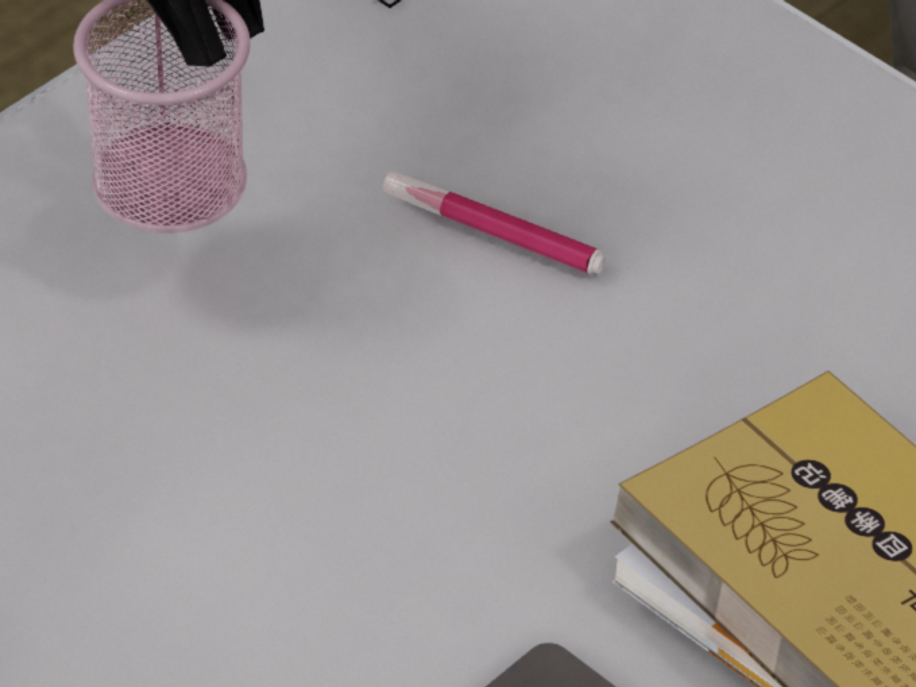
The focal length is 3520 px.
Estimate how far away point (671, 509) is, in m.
1.70
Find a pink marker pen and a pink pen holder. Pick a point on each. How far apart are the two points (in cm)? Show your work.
Pink marker pen: pixel (462, 207), depth ≈ 190.5 cm
Pink pen holder: pixel (197, 159), depth ≈ 176.9 cm
Difference across the image ≈ 13.0 cm
Depth difference = 190.5 - 176.9 = 13.6 cm
Total distance = √(difference across the image² + depth difference²) = √(13.0² + 13.6²) = 18.8 cm
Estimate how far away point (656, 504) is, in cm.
169.8
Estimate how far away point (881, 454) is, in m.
1.74
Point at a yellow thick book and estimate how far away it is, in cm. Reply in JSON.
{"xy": [865, 537], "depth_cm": 169.8}
